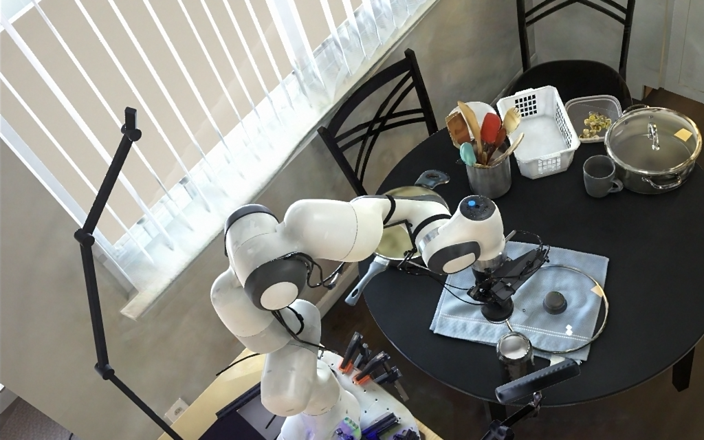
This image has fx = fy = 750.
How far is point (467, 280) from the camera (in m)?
2.140
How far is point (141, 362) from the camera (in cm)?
238.3
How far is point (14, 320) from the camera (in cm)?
194.0
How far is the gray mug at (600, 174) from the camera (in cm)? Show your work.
Real span ≈ 11.9 cm
Opposite edges: (594, 156), (607, 194)
Span in pixels = √((607 − 594)² + (194 − 156)²) = 40 px
Distance from the camera = focal length × real span ÷ span in pixels = 750 × 11.9 ÷ 40 = 223.1 cm
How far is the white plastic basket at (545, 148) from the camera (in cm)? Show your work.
Real span ≈ 19.2 cm
Opposite edges: (510, 142), (569, 121)
Span in pixels = √((569 − 510)² + (142 − 121)²) = 63 px
Distance from the camera = focal length × real span ÷ span in pixels = 750 × 19.2 ÷ 63 = 228.6 cm
